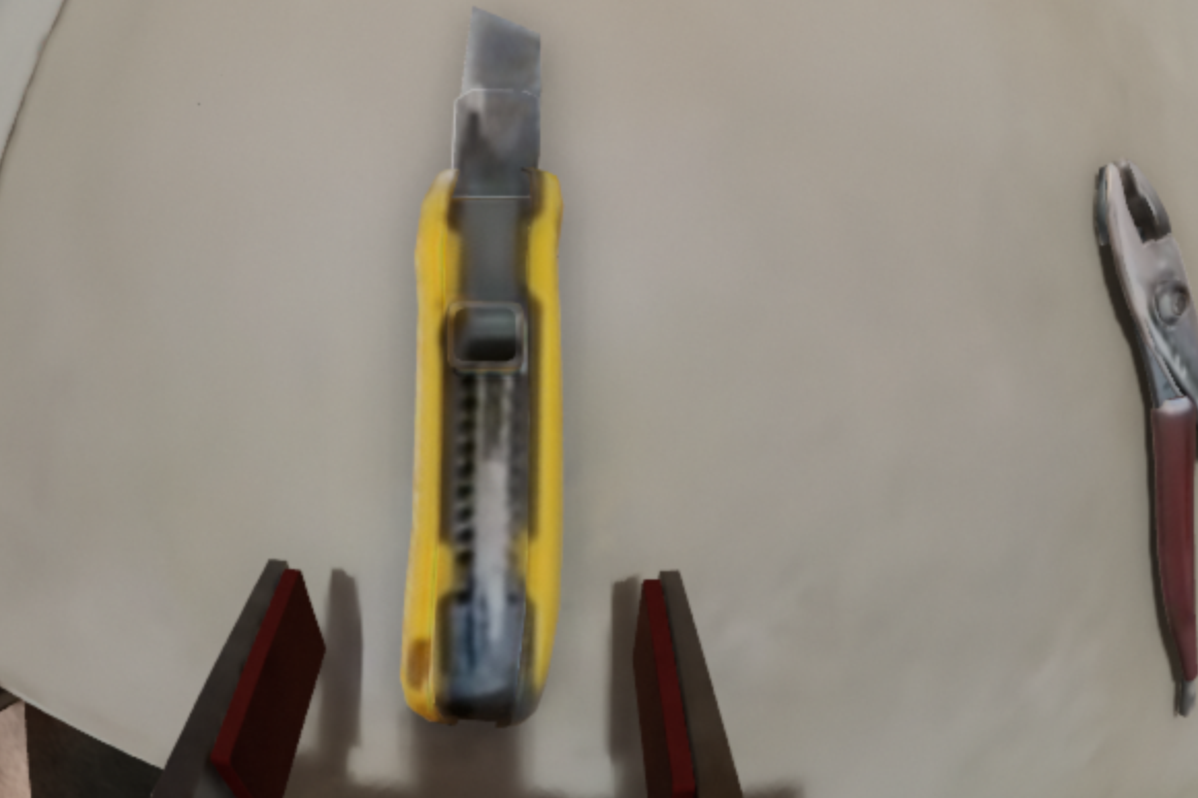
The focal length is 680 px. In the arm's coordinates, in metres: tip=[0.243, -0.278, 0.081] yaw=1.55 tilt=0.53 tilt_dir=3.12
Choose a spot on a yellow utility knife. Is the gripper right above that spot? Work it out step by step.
Yellow utility knife: at (467, 500)
Going straight down, the gripper lands at: (486, 578)
Gap right in the image ≈ -0.003 m
Gap up in the image ≈ 0.018 m
Image right, in the arm's axes = (cos(yaw), sin(yaw)) = (cos(1.55), sin(1.55)) = (0.021, 1.000)
Image up, in the arm's axes = (-sin(yaw), cos(yaw)) = (-1.000, 0.021)
Move = gap right * image right + gap up * image up = -0.003 * (0.021, 1.000) + 0.018 * (-1.000, 0.021) = (-0.018, -0.003) m
Target = tip + move = (0.243, -0.278) + (-0.018, -0.003) = (0.225, -0.281) m
Distance to move = sqrt((-0.018)^2 + (-0.003)^2) = 0.018 m
Lined up (within 0.02 m)? 0.018 < 0.02, so yes
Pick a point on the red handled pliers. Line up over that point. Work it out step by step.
Red handled pliers: at (1176, 401)
Going straight down, the gripper lands at: (486, 578)
Gap right in the image ≈ 0.211 m
Gap up in the image ≈ 0.032 m
Image right, in the arm's axes = (cos(yaw), sin(yaw)) = (cos(1.55), sin(1.55)) = (0.021, 1.000)
Image up, in the arm's axes = (-sin(yaw), cos(yaw)) = (-1.000, 0.021)
Move = gap right * image right + gap up * image up = 0.211 * (0.021, 1.000) + 0.032 * (-1.000, 0.021) = (-0.028, 0.212) m
Target = tip + move = (0.243, -0.278) + (-0.028, 0.212) = (0.215, -0.066) m
Distance to move = sqrt((-0.028)^2 + 0.212^2) = 0.214 m
Lined up already (within 0.02 m)? 0.214 >= 0.02, so no
